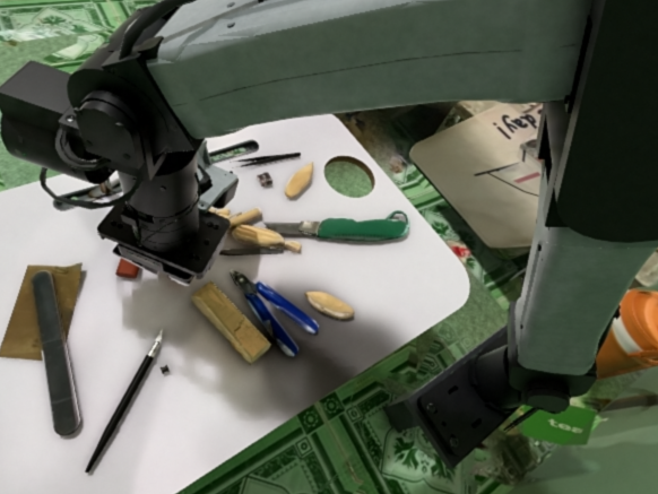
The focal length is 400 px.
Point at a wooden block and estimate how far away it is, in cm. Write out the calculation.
Pixel: (233, 328)
Edges: (200, 289), (261, 355)
Span in the image = sqrt((261 - 200)^2 + (355 - 289)^2) = 90 px
Actual span: about 9.7 cm
Distance = focal length * actual span / span in the image = 400 * 9.7 / 90 = 43.1 cm
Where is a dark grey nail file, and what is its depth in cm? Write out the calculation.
Pixel: (63, 373)
Edges: (41, 269), (69, 434)
Span in the image = sqrt((69 - 41)^2 + (434 - 269)^2) = 167 px
Actual span: about 17.0 cm
Distance = focal length * actual span / span in the image = 400 * 17.0 / 167 = 40.7 cm
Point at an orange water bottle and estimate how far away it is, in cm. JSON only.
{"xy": [625, 358], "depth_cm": 59.4}
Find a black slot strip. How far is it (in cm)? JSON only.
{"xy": [218, 155], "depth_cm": 55.7}
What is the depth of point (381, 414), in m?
0.69
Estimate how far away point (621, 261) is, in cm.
21.8
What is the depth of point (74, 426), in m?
0.36
